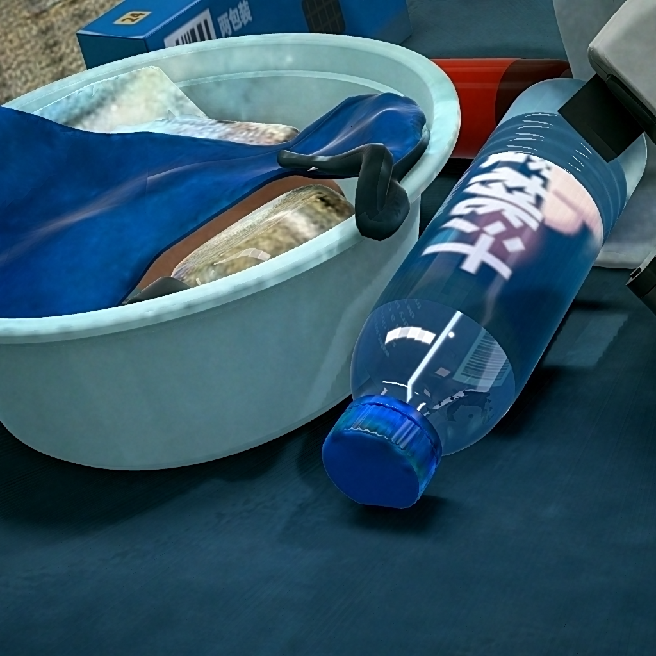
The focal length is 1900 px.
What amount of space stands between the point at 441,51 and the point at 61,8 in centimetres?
28.3

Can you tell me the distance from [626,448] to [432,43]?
437 millimetres

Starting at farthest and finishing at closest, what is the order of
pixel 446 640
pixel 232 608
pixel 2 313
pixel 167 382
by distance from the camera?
pixel 2 313 → pixel 167 382 → pixel 232 608 → pixel 446 640

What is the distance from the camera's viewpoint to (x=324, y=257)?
69.6cm

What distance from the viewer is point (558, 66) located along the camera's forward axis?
889mm

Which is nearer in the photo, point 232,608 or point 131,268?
point 232,608

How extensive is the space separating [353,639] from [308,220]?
18.1 centimetres

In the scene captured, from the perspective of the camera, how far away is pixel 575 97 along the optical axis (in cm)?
63.4

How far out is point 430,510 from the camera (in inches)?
27.69

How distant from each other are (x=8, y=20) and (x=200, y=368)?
55.3 cm

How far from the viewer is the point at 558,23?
830 mm

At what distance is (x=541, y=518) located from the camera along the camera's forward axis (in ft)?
2.243

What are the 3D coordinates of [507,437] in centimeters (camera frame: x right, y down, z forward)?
(6.9, 4.2, 73.3)

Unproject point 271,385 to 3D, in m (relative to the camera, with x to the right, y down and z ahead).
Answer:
(-0.022, 0.022, 0.739)

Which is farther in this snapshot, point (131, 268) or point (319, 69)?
point (319, 69)

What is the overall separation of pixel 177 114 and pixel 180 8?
7.3 centimetres

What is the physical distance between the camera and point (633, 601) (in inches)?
24.94

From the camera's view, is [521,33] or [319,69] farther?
[521,33]

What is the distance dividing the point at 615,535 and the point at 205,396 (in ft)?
0.551

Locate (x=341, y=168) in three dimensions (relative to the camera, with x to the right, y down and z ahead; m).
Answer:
(0.005, -0.062, 0.734)

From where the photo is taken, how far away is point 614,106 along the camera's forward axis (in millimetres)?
634

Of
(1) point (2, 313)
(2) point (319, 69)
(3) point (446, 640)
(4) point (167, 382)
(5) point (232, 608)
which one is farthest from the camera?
(2) point (319, 69)

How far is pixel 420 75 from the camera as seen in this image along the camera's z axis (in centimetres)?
81.3
